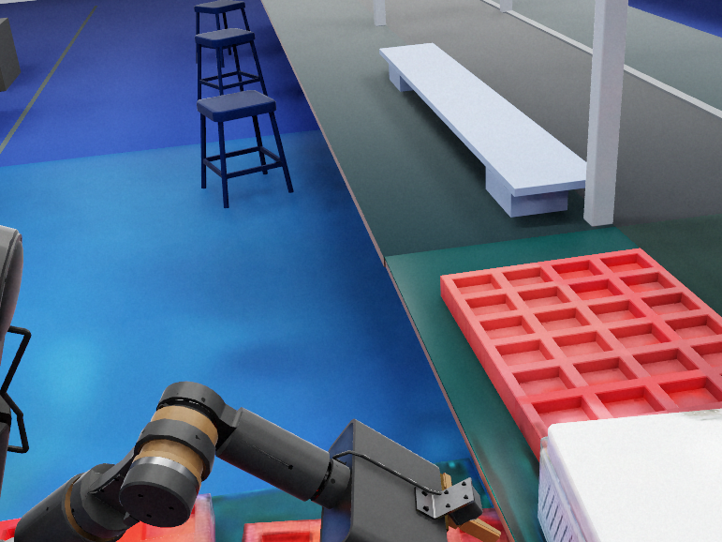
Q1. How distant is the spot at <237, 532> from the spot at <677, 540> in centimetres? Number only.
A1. 61.2

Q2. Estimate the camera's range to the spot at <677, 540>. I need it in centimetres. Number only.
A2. 70.2

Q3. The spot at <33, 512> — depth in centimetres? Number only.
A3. 71.2

